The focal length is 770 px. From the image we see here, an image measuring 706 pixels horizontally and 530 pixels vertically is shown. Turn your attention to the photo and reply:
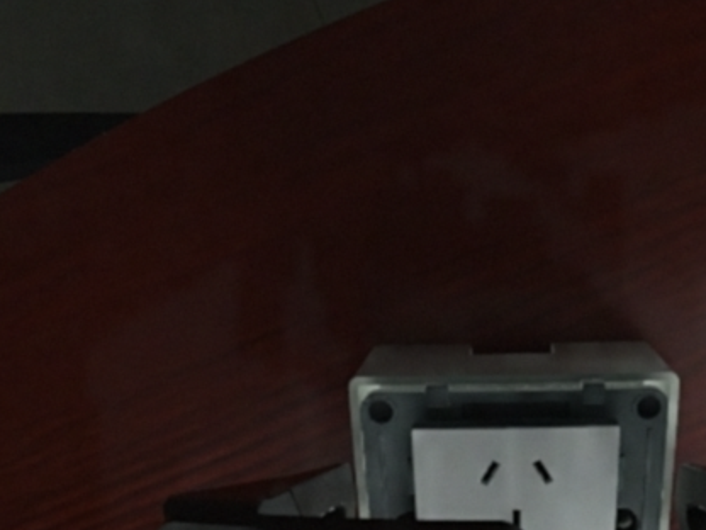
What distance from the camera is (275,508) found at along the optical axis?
15.0cm

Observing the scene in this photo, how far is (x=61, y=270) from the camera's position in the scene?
25.1 cm

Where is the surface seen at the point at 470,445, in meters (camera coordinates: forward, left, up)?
(0.191, -0.030, -0.046)

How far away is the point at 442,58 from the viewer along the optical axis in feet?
0.71

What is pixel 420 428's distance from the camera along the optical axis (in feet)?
0.64

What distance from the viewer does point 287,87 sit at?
22.7 centimetres

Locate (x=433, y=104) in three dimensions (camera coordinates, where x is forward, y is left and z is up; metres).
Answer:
(0.220, -0.023, 0.047)

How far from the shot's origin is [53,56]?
1021mm

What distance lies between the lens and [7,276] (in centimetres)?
25.5

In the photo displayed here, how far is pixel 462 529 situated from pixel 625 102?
13.8 centimetres

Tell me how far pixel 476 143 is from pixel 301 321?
0.250 ft

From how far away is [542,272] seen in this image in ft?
0.73

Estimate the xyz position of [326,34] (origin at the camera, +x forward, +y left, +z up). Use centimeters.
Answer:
(22.2, 0.9, 6.8)

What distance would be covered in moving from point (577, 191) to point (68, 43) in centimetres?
97.1

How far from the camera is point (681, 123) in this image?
0.683 feet
